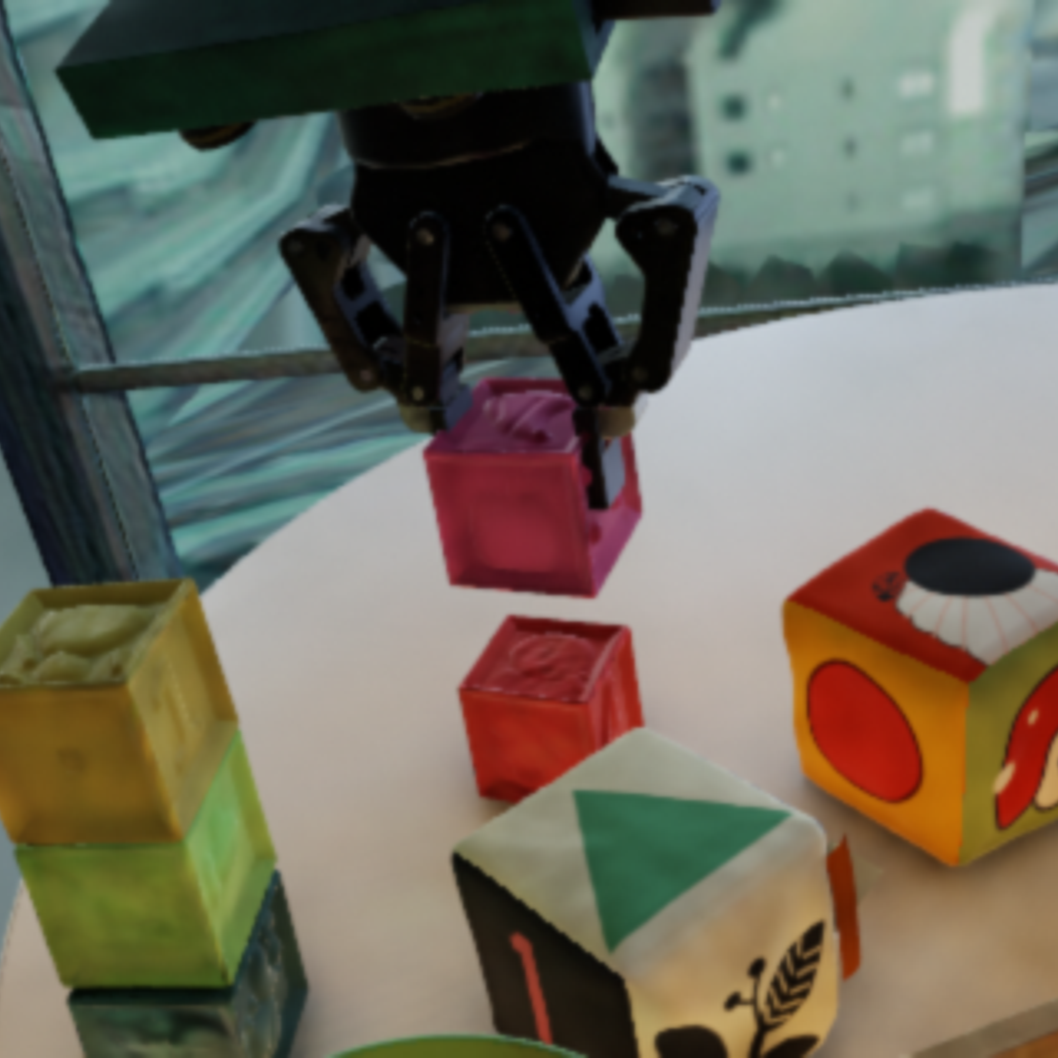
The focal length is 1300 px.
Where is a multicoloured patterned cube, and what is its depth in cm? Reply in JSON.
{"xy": [953, 643], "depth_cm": 41.3}
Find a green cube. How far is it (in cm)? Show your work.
Location: (200, 900)
Endpoints: (40, 927), (274, 843)
Span in the image = √((274 - 40)² + (927 - 843)²) = 249 px
Actual span ≈ 7.6 cm
Distance from the camera = focal length · actual span / span in the image = 1300 · 7.6 / 249 = 39.7 cm
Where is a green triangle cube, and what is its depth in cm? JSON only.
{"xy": [689, 930], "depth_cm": 33.3}
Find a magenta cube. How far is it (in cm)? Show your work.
Location: (533, 514)
Endpoints: (532, 376), (532, 594)
Span in the image = 594 - 376 = 218 px
Actual span ≈ 7.7 cm
Distance from the camera = focal length · actual span / span in the image = 1300 · 7.7 / 218 = 45.9 cm
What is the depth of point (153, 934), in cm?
37.9
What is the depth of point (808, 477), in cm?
70.2
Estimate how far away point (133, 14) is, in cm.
31.8
